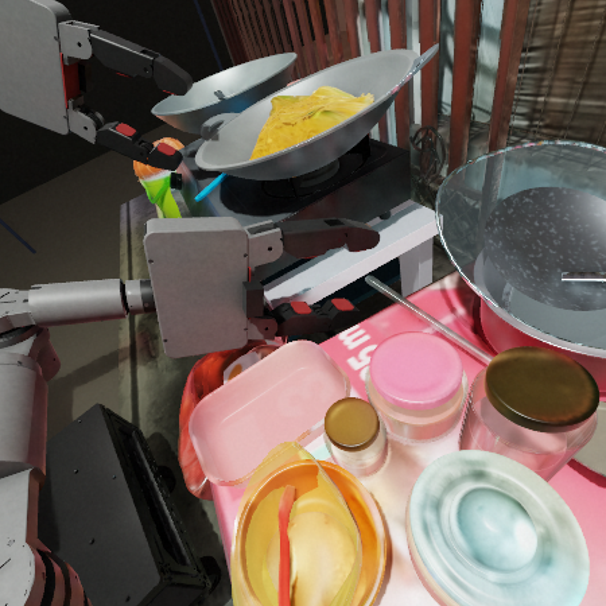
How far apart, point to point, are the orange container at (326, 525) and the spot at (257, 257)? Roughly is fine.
29 cm.

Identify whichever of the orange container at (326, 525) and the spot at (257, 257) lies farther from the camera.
The spot at (257, 257).

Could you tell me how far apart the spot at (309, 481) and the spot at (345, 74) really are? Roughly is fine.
71 cm.

